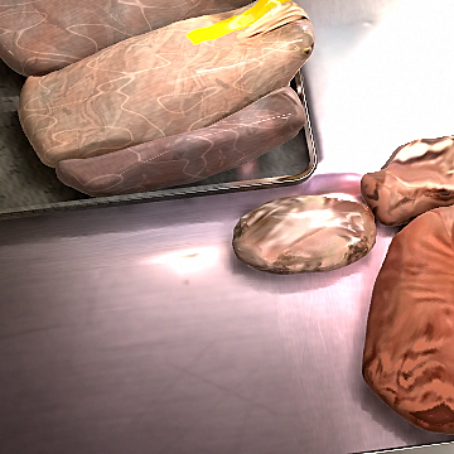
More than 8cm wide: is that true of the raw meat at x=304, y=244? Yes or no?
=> yes
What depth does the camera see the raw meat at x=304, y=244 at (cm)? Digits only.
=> 163
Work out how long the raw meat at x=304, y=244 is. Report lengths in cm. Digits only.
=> 19
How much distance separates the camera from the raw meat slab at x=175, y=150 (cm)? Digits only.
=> 162
